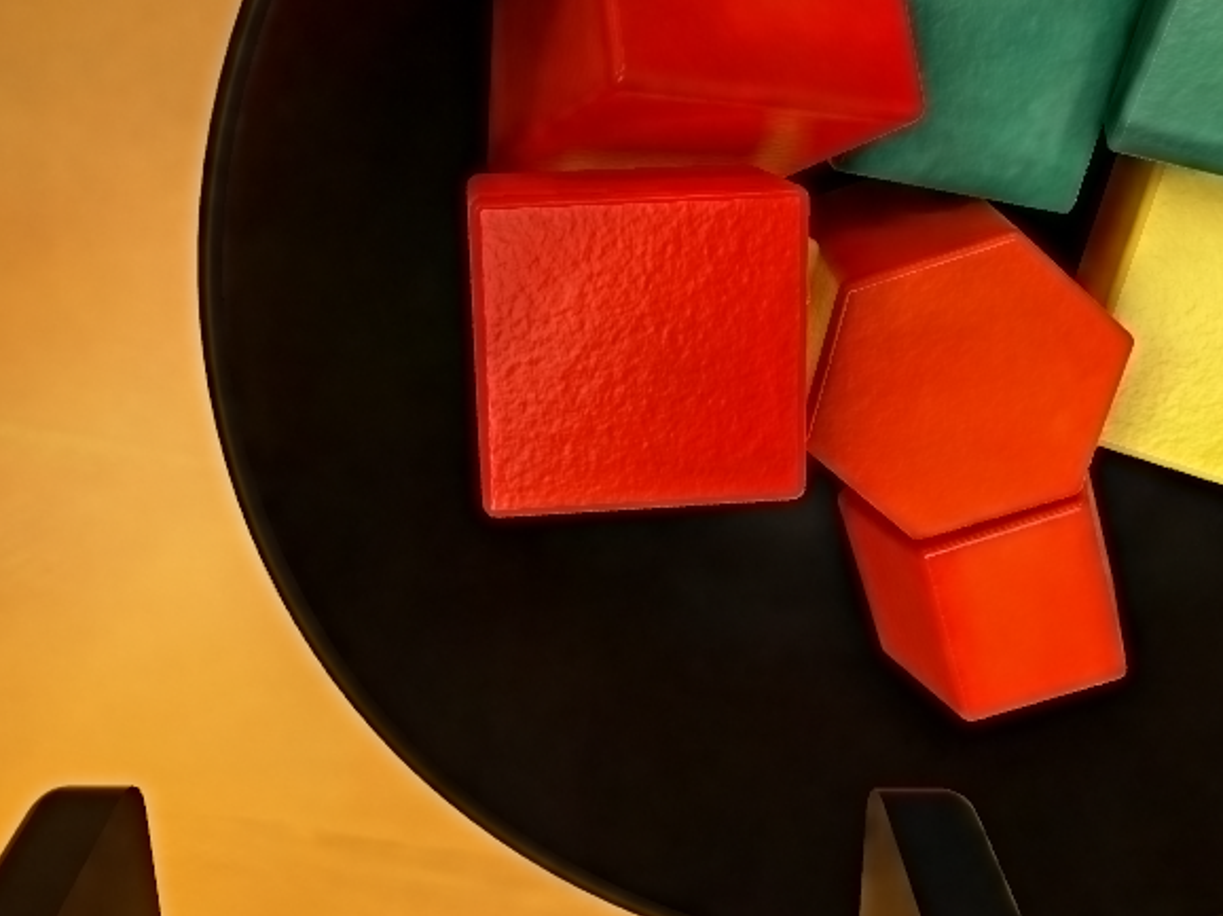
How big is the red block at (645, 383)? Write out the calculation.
True size ≈ 3.8 cm
Edges: (635, 167), (652, 507)
Size in pixels = sqrt((652 - 635)^2 + (507 - 167)^2) = 340 px
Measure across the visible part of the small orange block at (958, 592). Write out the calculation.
True size ≈ 3.5 cm
Edges: (872, 612), (1108, 560)
Size in pixels = sqrt((1108 - 872)^2 + (612 - 560)^2) = 242 px
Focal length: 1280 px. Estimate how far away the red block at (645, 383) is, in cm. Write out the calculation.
Depth = focal length * true size / size in pixels = 1280 * 3.8 / 340 = 14.3 cm
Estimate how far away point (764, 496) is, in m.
0.142
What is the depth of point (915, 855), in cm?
7.7
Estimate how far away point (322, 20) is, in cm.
13.9
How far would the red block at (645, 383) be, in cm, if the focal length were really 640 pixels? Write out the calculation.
Depth = focal length * true size / size in pixels = 640 * 3.8 / 340 = 7.2 cm
